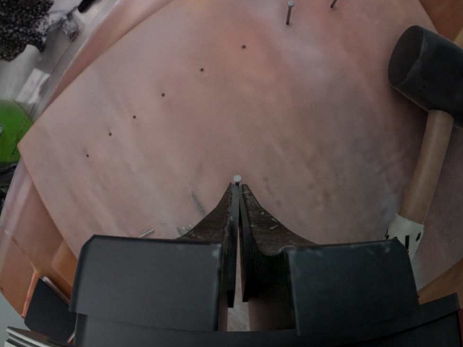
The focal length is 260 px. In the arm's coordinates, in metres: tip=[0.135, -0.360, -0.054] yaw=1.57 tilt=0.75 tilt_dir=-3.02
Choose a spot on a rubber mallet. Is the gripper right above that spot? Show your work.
Rubber mallet: at (450, 69)
Spot straight below the gripper: (242, 169)
Error right in the picture: about 0.125 m
Error up in the picture: about 0.073 m
Picture right, in the arm's axes = (cos(yaw), sin(yaw)) = (cos(1.57), sin(1.57)) = (0.001, 1.000)
Picture up, in the arm's axes = (-sin(yaw), cos(yaw)) = (-1.000, 0.001)
Move = error right * picture right + error up * picture up = 0.125 * (0.001, 1.000) + 0.073 * (-1.000, 0.001) = (-0.073, 0.125) m
Goal = tip + move = (0.135, -0.360) + (-0.073, 0.125) = (0.062, -0.235) m
Length of the move = sqrt((-0.073)^2 + 0.125^2) = 0.145 m
Lined up (within 0.02 m)? 0.145 >= 0.02, so no
